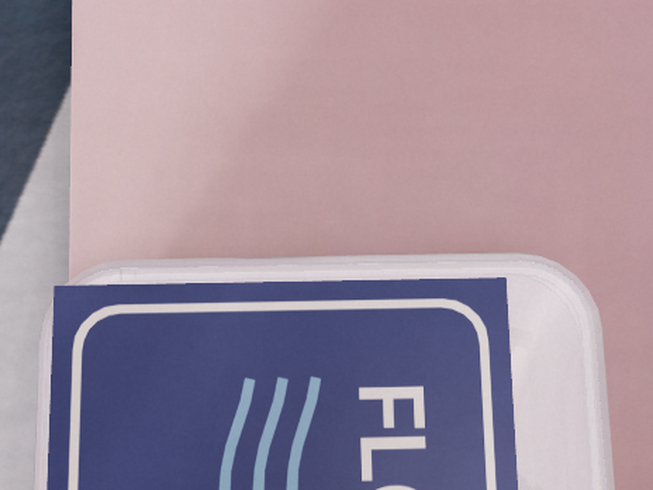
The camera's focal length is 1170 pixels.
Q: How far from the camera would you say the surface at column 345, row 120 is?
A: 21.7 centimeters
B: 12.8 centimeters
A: B
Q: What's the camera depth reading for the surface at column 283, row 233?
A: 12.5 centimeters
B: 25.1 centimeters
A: A
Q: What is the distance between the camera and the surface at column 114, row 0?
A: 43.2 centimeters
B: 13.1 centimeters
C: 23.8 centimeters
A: B
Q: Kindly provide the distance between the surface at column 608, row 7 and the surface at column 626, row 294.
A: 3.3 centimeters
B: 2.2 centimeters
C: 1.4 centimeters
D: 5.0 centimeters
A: A
